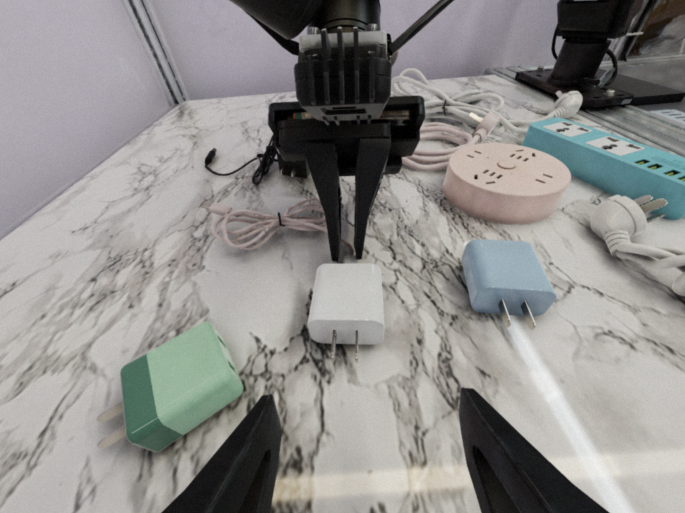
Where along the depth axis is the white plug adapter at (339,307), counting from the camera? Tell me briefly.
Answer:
Approximately 15.2 centimeters.
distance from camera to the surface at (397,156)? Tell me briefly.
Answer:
Depth: 21.1 centimeters.
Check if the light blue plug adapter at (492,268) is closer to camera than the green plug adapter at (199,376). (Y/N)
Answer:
N
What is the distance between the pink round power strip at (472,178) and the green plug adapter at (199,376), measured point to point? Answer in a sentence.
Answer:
I get 24.3 centimeters.
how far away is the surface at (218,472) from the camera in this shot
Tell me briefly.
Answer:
Roughly 6.5 centimeters.
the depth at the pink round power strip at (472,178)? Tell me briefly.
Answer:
Approximately 23.3 centimeters.
